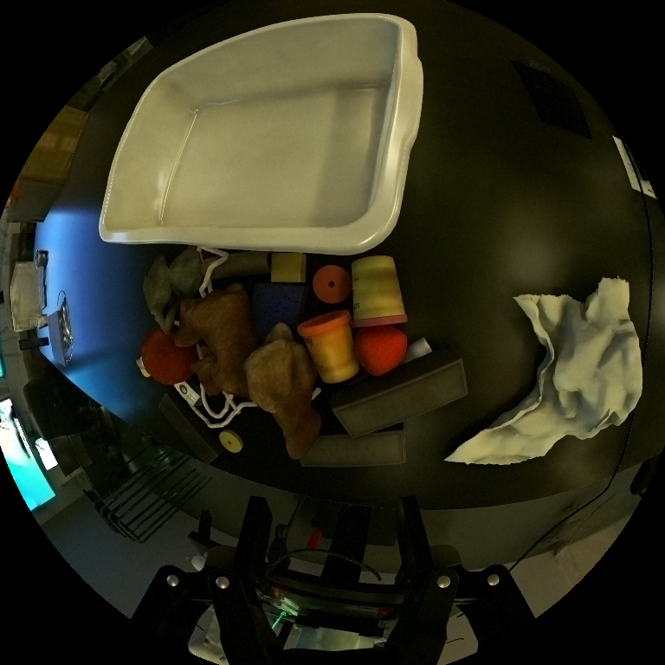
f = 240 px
Depth difference? the white plastic tub at (252, 157) vs. the white cloth at (585, 335). (in inches) Roughly is fine. Return JSON.
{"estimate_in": 4}
Tell me the distance between the camera and the point at (444, 467). (in inches) Roughly is fine. Return JSON.
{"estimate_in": 10}
Determine the distance from the white cloth at (585, 335) to the dark grey block at (413, 385). (in inches) Roughly is fine. Return JSON.
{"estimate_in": 7}
